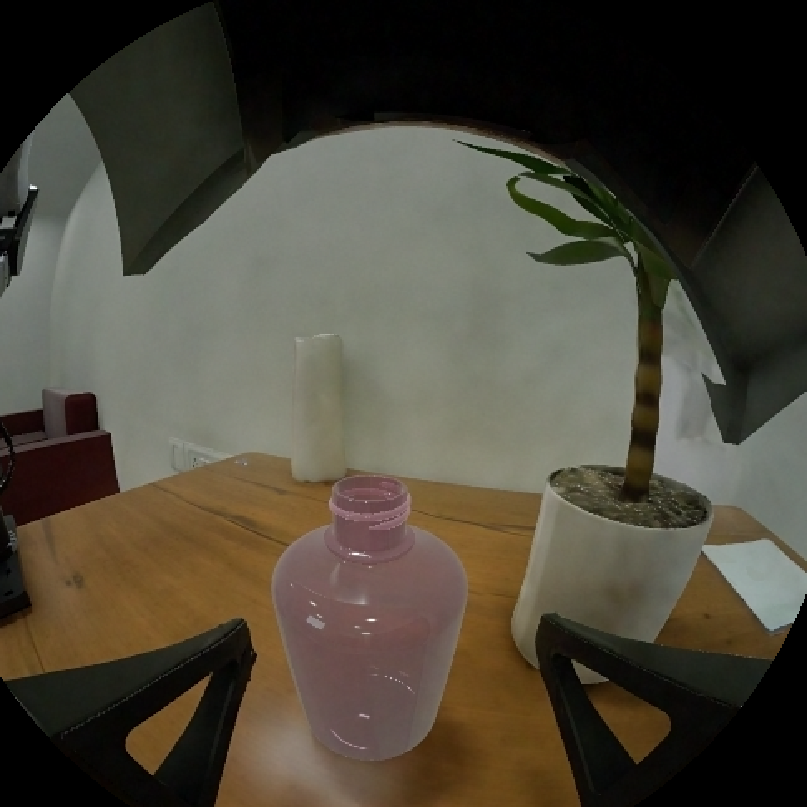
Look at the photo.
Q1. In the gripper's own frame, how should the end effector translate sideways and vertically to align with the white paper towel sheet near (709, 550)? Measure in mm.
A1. 349 right and 80 down

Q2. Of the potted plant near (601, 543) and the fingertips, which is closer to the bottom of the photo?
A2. the fingertips

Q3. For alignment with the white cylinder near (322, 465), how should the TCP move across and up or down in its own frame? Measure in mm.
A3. 88 left and 29 down

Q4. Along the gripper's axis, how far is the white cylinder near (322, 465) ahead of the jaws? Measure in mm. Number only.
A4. 359

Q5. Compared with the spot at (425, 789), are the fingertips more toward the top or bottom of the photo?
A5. top

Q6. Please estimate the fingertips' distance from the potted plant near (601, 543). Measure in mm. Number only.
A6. 96

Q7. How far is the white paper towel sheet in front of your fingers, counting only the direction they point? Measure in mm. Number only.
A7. 101

